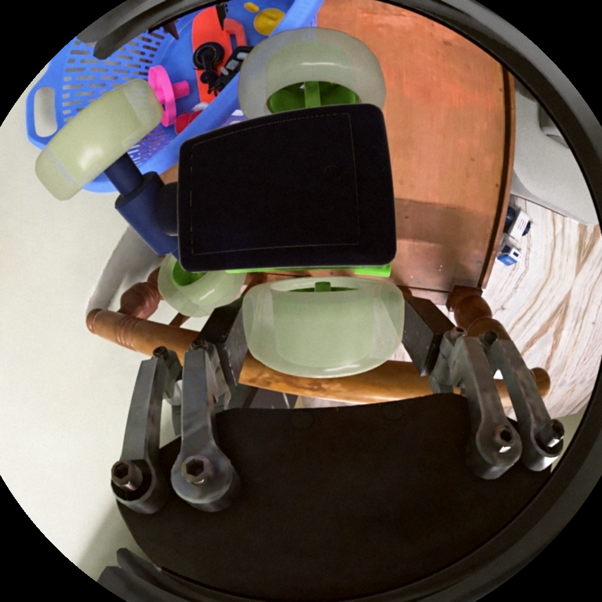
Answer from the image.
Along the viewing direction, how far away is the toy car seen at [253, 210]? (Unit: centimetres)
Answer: Depth: 8.7 cm.
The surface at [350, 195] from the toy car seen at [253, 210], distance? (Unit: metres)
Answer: Close to 0.037 m.
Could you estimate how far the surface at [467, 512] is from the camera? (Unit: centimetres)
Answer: Around 2.2 cm.
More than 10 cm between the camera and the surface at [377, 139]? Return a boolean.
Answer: False
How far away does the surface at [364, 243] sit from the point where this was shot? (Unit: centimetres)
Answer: Depth: 8.2 cm.
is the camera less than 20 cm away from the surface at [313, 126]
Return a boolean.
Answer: True
